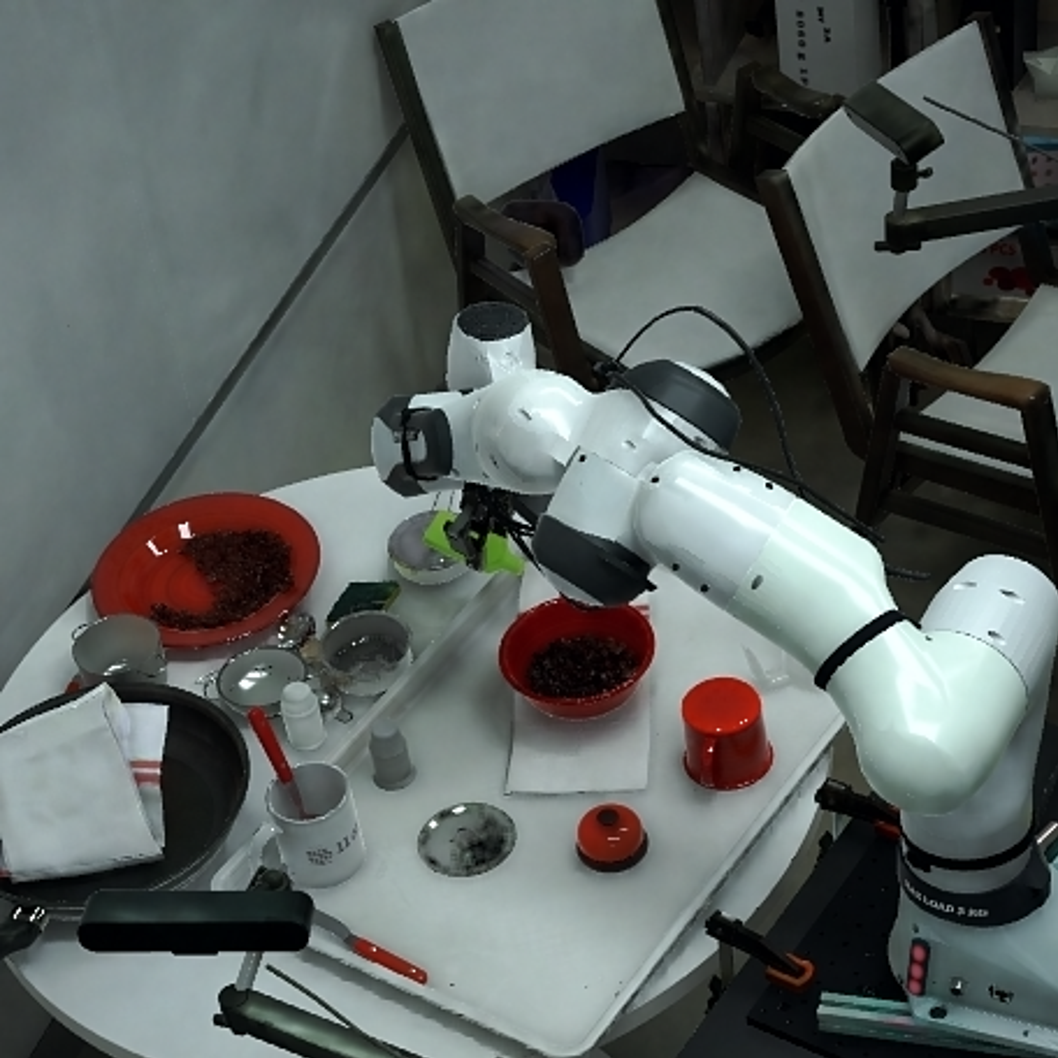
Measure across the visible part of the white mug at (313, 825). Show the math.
Actual size ~ 12.3 cm
Edges: (299, 883), (330, 763)
Size in the image = sqrt((330 - 299)**2 + (883 - 763)**2) = 124 px
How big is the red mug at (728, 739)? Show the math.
Actual size ~ 11.4 cm
Edges: (728, 677), (728, 791)
Size in the image = 791 - 677 = 114 px
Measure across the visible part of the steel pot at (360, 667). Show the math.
Actual size ~ 10.3 cm
Edges: (332, 684), (398, 617)
Size in the image = sqrt((398 - 332)**2 + (684 - 617)**2) = 94 px
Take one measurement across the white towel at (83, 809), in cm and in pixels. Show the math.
Actual size ~ 18.1 cm
Edges: (83, 696), (83, 874)
Size in the image = 874 - 696 = 178 px
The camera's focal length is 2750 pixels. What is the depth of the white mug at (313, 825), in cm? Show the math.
Distance from the camera = focal length * actual size / size in the image = 2750 * 12.3 / 124 = 272.8 cm
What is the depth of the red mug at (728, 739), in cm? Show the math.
Distance from the camera = focal length * actual size / size in the image = 2750 * 11.4 / 114 = 275.0 cm
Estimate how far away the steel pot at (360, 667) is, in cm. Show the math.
Distance from the camera = focal length * actual size / size in the image = 2750 * 10.3 / 94 = 301.3 cm
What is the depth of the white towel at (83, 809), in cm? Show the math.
Distance from the camera = focal length * actual size / size in the image = 2750 * 18.1 / 178 = 279.6 cm
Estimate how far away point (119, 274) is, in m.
3.321
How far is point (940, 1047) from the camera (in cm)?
240.2
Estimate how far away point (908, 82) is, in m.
3.654
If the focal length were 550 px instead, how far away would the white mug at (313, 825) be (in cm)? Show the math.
Distance from the camera = focal length * actual size / size in the image = 550 * 12.3 / 124 = 54.6 cm
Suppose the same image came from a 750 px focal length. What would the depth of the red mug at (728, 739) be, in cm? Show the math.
Distance from the camera = focal length * actual size / size in the image = 750 * 11.4 / 114 = 75.0 cm
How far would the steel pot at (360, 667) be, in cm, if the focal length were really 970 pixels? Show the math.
Distance from the camera = focal length * actual size / size in the image = 970 * 10.3 / 94 = 106.3 cm
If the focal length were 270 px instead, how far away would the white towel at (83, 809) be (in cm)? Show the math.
Distance from the camera = focal length * actual size / size in the image = 270 * 18.1 / 178 = 27.5 cm
